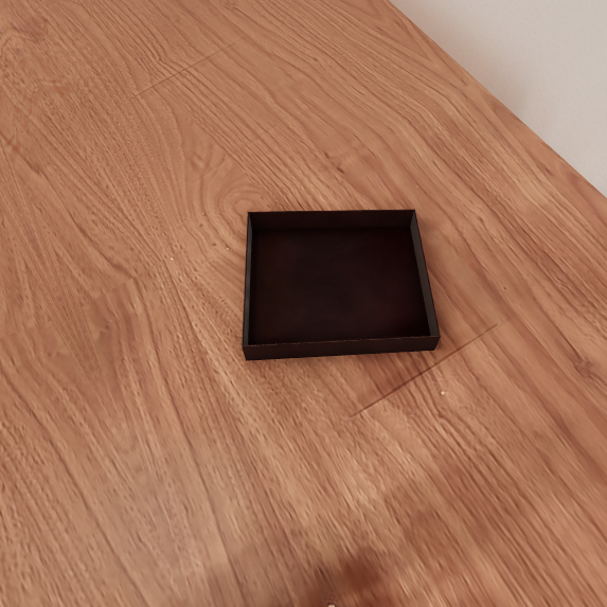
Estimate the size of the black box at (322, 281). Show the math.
Physical span ≈ 13.7 cm
Endpoints: (244, 286), (428, 276)
Apparent span = sqrt((428 - 244)^2 + (286 - 276)^2) = 184 px
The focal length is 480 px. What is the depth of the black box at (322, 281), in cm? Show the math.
Distance from the camera = focal length * physical span / apparent span = 480 * 13.7 / 184 = 35.7 cm
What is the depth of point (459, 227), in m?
0.41
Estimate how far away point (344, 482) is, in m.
0.29
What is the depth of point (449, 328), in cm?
35.4
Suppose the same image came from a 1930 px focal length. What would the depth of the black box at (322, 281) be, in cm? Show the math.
Distance from the camera = focal length * physical span / apparent span = 1930 * 13.7 / 184 = 143.7 cm
